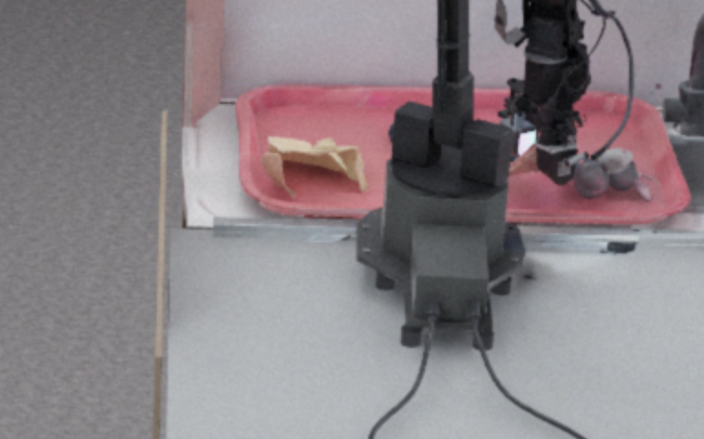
Q1. Find out if the gray animal at 610,170 is farther than 2m from the camera
Reply YES or NO.
A1. YES

Q2. Quick check: how far is the yellow cloth at 316,153 from the gray animal at 610,170 (m)? Use a full sentence.
A2. The actual distance between the yellow cloth at 316,153 and the gray animal at 610,170 is close to 0.27m.

Q3. Depth to the yellow cloth at 316,153, please. I need it in m. Use a full sentence.
A3. Looking through the camera, the yellow cloth at 316,153 is about 3.00m away.

Q4. How far into the scene is the spot at 407,306, counting from the camera (m)? Use a full sentence.
A4. In this image, the depth of the spot at 407,306 is roughly 2.75m.

